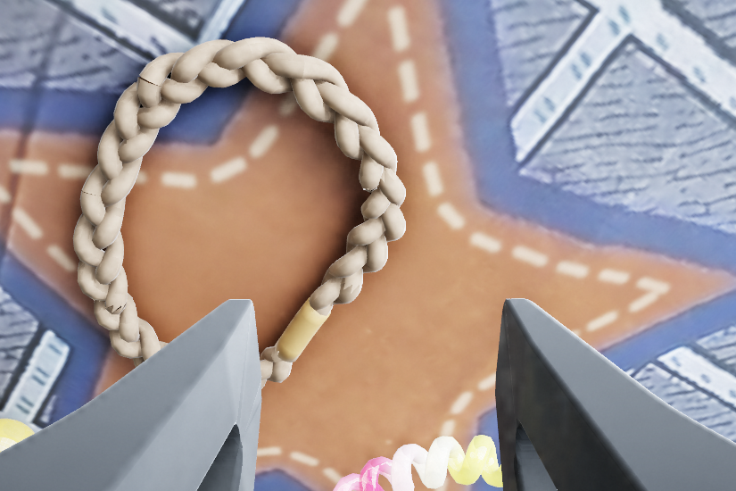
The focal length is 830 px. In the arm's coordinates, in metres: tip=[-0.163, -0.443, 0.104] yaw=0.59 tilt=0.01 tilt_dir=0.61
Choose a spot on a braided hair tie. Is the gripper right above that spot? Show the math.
Braided hair tie: pixel (265, 67)
Spot straight below the gripper: (377, 212)
Gap right in the image ≈ -0.015 m
Gap up in the image ≈ 0.022 m
Image right, in the arm's axes = (cos(yaw), sin(yaw)) = (cos(0.59), sin(0.59)) = (0.831, 0.556)
Image up, in the arm's axes = (-sin(yaw), cos(yaw)) = (-0.556, 0.831)
Move = gap right * image right + gap up * image up = -0.015 * (0.831, 0.556) + 0.022 * (-0.556, 0.831) = (-0.025, 0.010) m
New position = tip + move = (-0.163, -0.443) + (-0.025, 0.010) = (-0.188, -0.433) m
Length of the move = sqrt((-0.025)^2 + 0.010^2) = 0.027 m
Lined up (within 0.02 m)? 0.027 >= 0.02, so no
